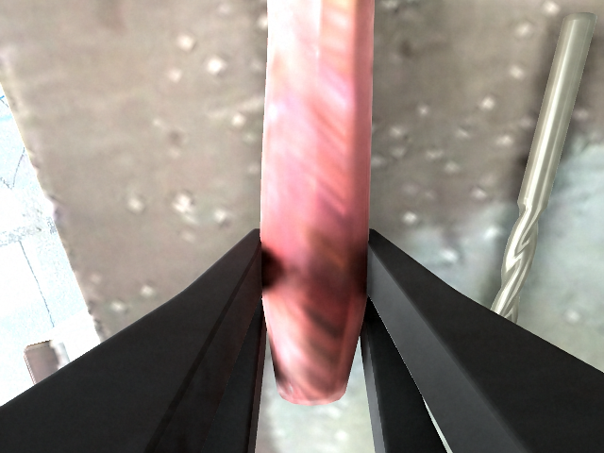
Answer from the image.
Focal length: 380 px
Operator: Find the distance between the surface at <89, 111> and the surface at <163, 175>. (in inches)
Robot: 0.9 inches
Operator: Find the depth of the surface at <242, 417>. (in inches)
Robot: 2.5 inches
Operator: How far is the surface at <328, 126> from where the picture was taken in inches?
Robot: 2.5 inches
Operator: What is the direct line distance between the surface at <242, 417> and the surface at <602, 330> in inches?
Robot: 3.7 inches
